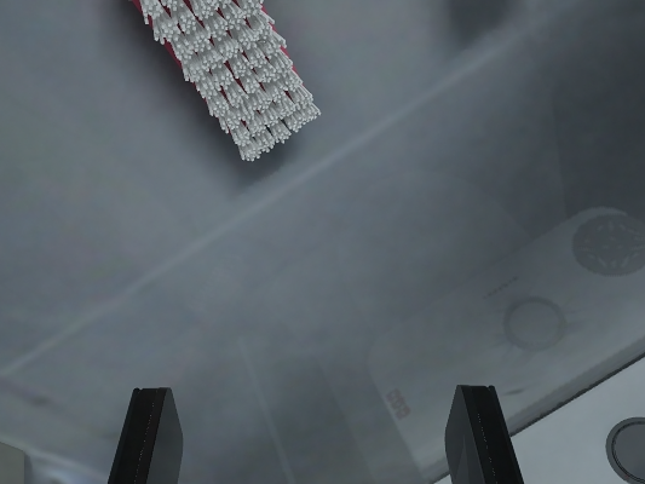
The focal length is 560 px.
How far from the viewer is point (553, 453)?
55.0 centimetres

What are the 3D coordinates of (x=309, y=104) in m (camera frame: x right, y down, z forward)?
(-0.005, -0.049, 0.197)

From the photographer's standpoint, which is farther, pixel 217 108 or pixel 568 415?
pixel 568 415

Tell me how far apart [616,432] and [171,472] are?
0.54m

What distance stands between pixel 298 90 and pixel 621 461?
1.639ft

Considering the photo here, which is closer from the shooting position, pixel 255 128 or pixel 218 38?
pixel 218 38

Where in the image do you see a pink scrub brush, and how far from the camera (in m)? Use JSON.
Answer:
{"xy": [252, 49], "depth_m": 0.180}

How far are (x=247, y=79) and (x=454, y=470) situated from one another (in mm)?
131

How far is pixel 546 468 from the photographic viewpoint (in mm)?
545

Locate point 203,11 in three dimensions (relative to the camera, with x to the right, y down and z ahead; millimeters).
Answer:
(-34, -67, 161)

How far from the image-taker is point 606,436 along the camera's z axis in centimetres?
54.1

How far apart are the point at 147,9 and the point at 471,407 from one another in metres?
0.14

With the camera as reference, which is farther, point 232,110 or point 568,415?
point 568,415

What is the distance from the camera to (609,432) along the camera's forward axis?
1.777ft

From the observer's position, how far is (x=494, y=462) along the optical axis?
96 millimetres

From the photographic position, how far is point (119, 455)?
3.82 inches

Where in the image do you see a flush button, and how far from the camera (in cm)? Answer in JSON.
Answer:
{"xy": [643, 448], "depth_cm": 52.1}

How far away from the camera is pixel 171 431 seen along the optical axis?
0.11 metres

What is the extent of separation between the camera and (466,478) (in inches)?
4.13
